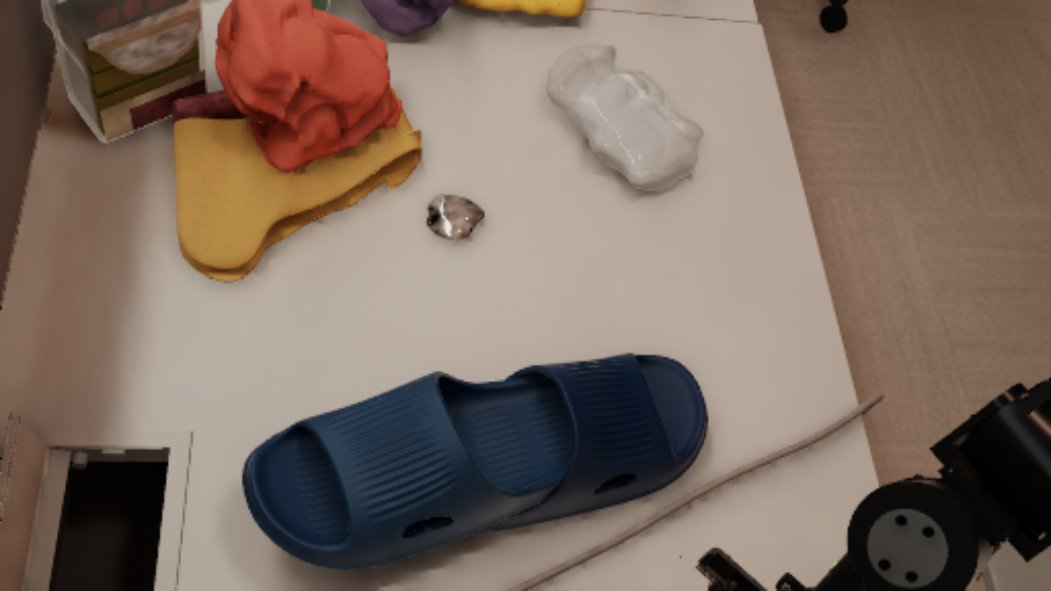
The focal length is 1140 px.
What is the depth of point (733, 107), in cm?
115.0
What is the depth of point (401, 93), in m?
1.083
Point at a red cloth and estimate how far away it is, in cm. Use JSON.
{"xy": [315, 70], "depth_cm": 93.4}
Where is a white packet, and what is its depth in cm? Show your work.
Pixel: (631, 107)
Opposite edges: (559, 55), (684, 176)
Apparent span = √((684 - 559)² + (176 - 55)²) = 174 px
Real span ≈ 17.0 cm
Distance from the camera = focal length · real span / apparent span = 1140 · 17.0 / 174 = 111.4 cm
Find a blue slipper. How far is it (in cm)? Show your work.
Pixel: (323, 501)
Opposite edges: (383, 391), (439, 545)
Apparent span = √((439 - 383)² + (545 - 391)²) = 164 px
Real span ≈ 11.4 cm
Distance from the camera = focal length · real span / apparent span = 1140 · 11.4 / 164 = 79.2 cm
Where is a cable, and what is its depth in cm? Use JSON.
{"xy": [618, 538], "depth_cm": 86.3}
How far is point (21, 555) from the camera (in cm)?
77.9
